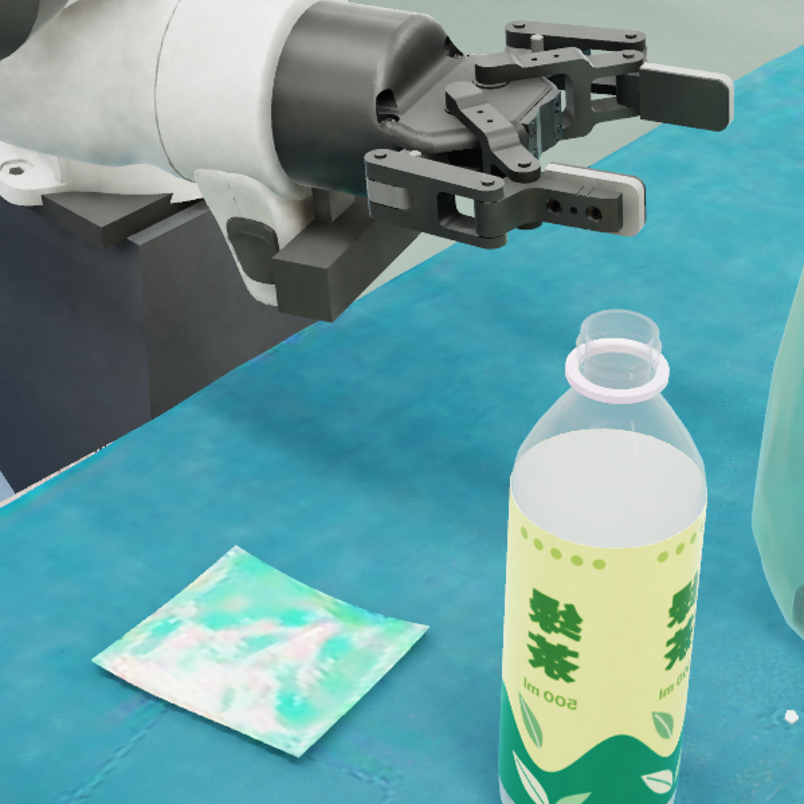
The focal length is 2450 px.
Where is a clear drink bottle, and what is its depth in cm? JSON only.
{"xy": [584, 628], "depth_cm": 82.2}
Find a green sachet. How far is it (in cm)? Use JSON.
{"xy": [266, 623], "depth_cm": 98.6}
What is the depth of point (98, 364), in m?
1.30
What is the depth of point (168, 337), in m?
1.27
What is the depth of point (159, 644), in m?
0.97
